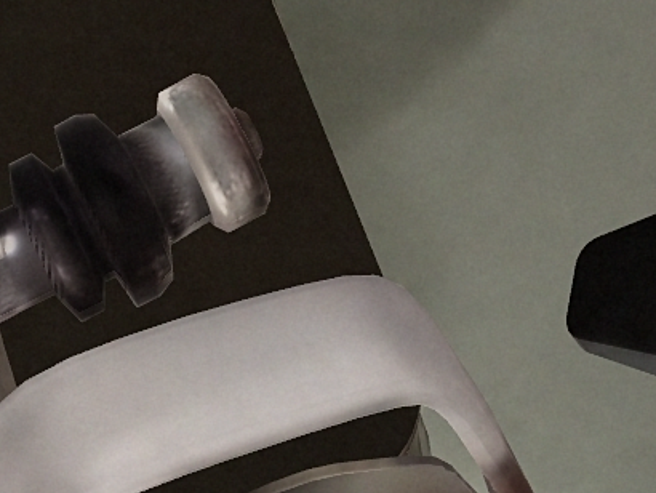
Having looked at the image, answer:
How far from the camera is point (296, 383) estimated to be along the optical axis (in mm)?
340

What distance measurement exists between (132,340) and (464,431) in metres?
0.028

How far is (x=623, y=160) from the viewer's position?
613mm

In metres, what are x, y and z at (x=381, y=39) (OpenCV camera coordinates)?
(0.007, -0.028, 0.624)

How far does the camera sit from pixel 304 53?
0.624 meters

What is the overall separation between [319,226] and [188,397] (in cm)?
17.9

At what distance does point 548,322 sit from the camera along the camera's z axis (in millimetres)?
603

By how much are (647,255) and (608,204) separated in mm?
142

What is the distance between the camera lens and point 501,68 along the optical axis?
24.43 inches

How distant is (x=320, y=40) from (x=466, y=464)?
0.065m

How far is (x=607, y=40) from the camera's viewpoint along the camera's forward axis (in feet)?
2.038

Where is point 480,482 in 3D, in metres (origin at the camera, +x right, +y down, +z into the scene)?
(0.019, 0.030, 0.594)

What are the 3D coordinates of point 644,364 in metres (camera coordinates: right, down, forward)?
(0.032, 0.012, 0.467)

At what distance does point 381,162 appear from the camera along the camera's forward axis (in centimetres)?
61.6

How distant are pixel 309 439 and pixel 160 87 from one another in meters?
0.047

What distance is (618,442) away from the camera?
0.595 meters

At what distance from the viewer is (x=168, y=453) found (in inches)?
13.21
